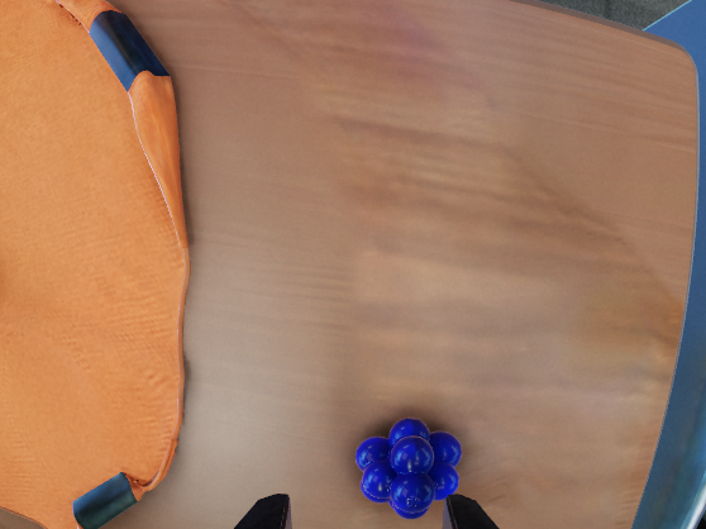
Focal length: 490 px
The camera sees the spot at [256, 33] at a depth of 19.1 centimetres.
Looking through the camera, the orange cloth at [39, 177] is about 19.8 centimetres away.
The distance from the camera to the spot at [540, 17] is 18.8 centimetres.
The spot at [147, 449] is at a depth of 21.2 centimetres.
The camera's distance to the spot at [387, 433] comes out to 21.0 centimetres.
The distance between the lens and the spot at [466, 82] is 19.2 centimetres.
